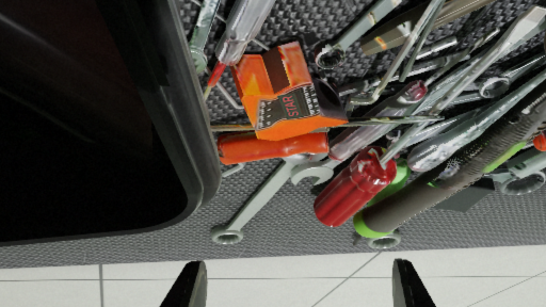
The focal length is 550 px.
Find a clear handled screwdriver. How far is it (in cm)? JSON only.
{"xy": [249, 9], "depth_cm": 23.8}
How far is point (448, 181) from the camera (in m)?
0.37
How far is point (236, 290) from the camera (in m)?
0.71
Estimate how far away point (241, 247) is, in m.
0.55
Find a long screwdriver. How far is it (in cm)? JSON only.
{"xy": [348, 200], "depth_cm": 39.7}
